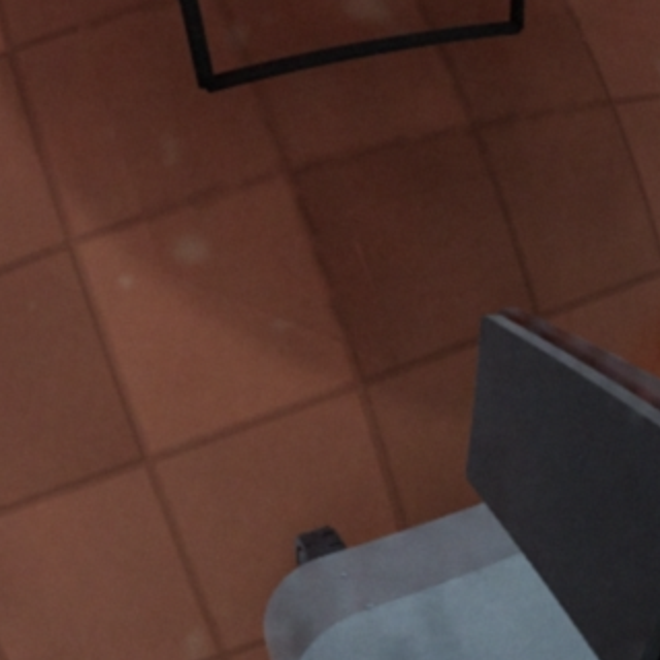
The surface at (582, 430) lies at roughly 7 centimeters from the camera.
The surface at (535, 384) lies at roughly 8 centimeters from the camera.
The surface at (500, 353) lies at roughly 9 centimeters from the camera.
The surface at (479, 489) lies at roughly 10 centimeters from the camera.
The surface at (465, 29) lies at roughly 88 centimeters from the camera.
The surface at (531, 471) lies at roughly 8 centimeters from the camera.
